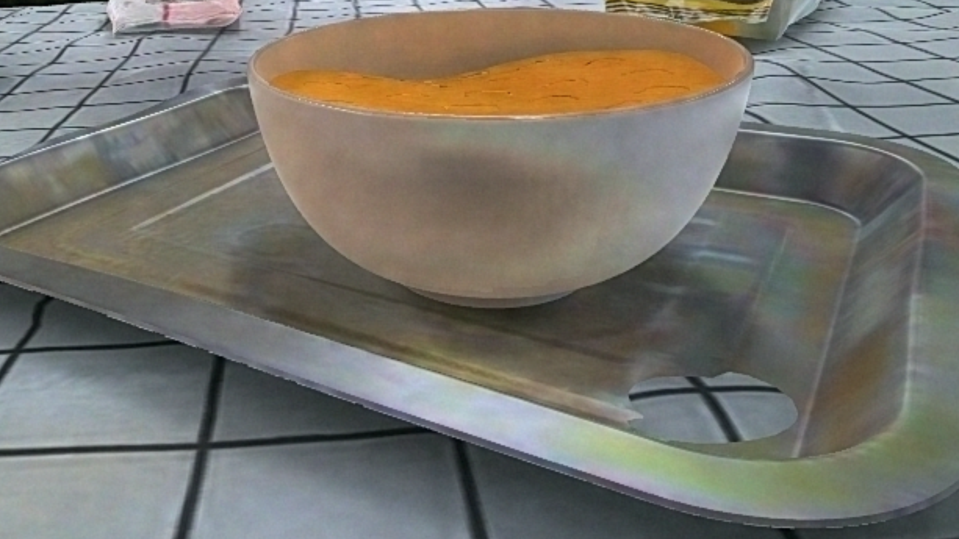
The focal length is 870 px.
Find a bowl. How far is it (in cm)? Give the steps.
Location: (404, 186)
Edge pixels: (271, 157), (727, 157)
Size in the image = 727 - 271 = 456 px
Real size ≈ 9.2 cm
Distance = focal length · real size / size in the image = 870 · 9.2 / 456 = 17.6 cm
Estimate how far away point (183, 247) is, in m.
0.237
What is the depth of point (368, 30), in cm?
25.0
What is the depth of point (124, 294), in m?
0.178
